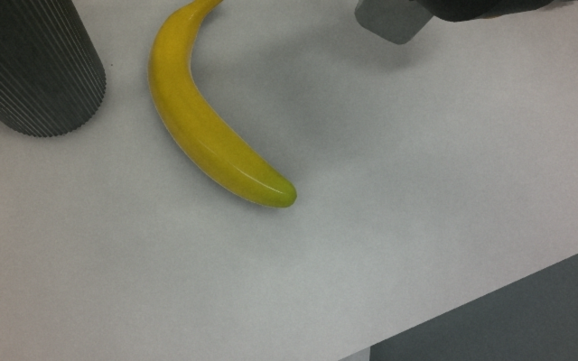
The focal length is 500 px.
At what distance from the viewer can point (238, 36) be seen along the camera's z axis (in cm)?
45.9

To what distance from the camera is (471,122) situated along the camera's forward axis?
47.5cm

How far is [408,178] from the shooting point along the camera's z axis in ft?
1.486

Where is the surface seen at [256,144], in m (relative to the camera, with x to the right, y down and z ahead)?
(-0.028, -0.031, 0.439)

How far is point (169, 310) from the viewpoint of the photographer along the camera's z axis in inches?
15.70

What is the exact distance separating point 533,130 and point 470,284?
0.537ft

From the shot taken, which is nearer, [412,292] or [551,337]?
[412,292]

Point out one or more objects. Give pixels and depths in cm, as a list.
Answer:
- yellow banana (206,151): 39.1 cm

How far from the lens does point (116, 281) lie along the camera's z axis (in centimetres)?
39.8

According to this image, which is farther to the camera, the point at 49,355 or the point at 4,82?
the point at 49,355

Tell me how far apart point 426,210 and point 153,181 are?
0.238 meters

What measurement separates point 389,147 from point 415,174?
0.034 meters

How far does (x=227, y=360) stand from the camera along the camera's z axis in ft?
1.301

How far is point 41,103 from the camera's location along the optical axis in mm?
349

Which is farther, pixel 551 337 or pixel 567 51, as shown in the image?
pixel 551 337

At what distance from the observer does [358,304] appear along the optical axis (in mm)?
421

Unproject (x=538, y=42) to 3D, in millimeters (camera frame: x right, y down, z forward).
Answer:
(251, -138, 505)

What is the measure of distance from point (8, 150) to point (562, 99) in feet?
1.660
